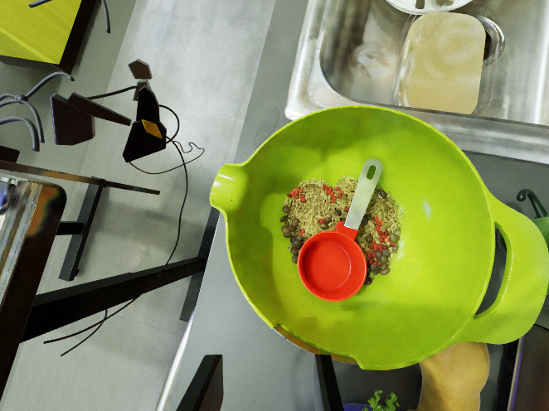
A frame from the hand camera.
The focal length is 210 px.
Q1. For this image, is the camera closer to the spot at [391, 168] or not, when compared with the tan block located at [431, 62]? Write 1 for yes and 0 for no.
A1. 1

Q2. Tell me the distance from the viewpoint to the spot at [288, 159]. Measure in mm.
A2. Approximately 206 millimeters.

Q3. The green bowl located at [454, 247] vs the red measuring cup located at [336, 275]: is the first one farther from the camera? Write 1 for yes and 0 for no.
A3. 0

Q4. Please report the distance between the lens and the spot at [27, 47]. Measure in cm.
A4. 124.3 centimeters, roughly.

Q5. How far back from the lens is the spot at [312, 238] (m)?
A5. 0.191 meters from the camera.

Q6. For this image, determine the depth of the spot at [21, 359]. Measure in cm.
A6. That's 128.6 centimeters.

